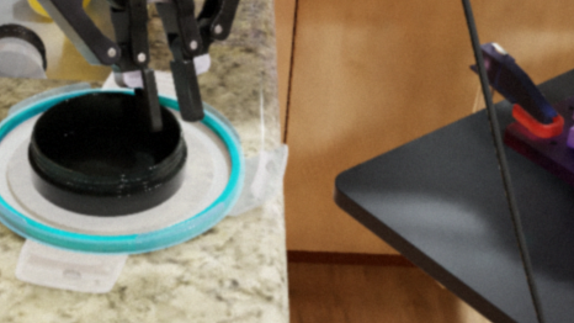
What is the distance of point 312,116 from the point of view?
1785 millimetres

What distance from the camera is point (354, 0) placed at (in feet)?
5.526

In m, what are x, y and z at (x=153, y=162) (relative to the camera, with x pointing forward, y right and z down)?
(0.784, -0.082, 0.000)

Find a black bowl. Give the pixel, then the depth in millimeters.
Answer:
(89, 153), 786 millimeters

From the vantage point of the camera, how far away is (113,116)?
80.8 cm

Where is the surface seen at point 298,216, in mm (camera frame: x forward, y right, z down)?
(1885, 17, 80)

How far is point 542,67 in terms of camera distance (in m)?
1.753

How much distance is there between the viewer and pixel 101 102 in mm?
801

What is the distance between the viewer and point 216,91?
866 mm

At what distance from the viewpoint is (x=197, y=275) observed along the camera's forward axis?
2.332 ft

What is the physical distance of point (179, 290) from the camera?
0.699 meters
